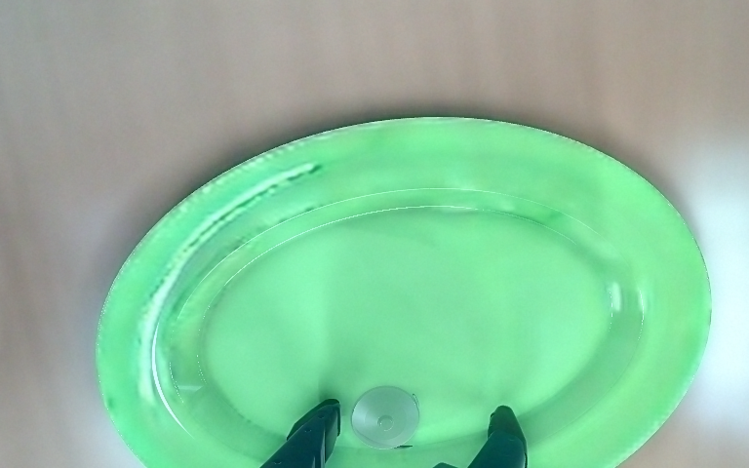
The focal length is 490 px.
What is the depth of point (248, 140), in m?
0.18
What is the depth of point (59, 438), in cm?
19.4
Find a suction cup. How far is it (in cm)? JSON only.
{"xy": [388, 422], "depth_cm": 19.1}
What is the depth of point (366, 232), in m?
0.18
